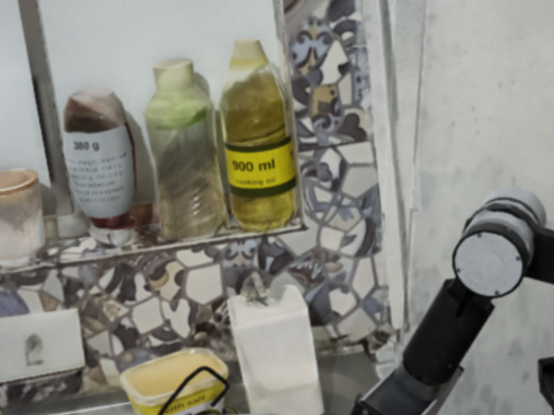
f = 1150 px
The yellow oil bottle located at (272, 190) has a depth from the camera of 1.40 m.
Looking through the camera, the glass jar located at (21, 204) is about 1.38 m away.
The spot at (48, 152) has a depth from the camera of 1.44 m.
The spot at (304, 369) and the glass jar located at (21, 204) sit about 0.39 m from each other.
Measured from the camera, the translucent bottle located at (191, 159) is 1.40 m away.
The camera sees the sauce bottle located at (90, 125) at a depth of 1.36 m.
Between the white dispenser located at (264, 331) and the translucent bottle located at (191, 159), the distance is 0.23 m.
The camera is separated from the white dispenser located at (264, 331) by 1.37 m.
